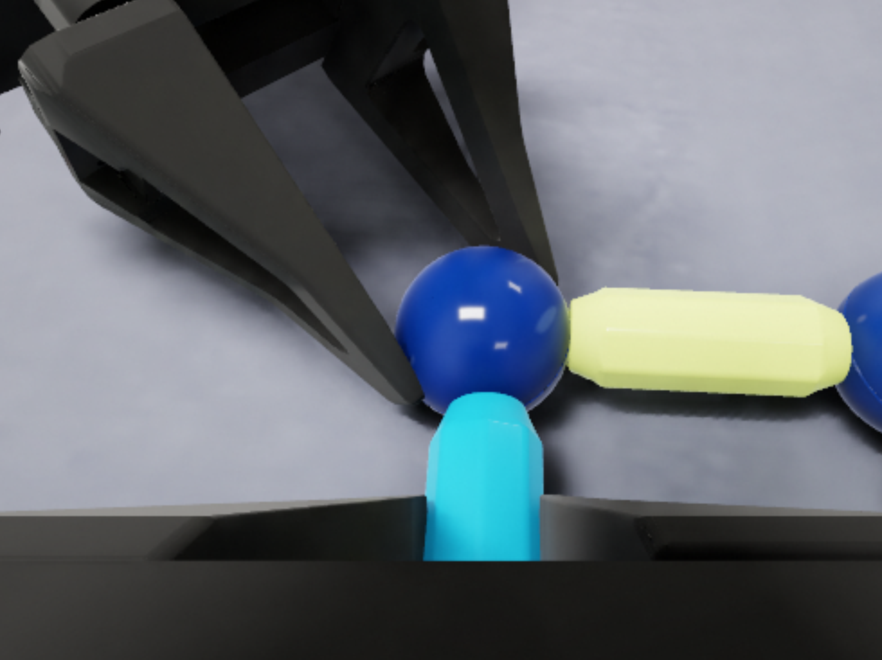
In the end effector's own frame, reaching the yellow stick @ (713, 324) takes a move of 41 mm right, 31 mm up and 17 mm forward.
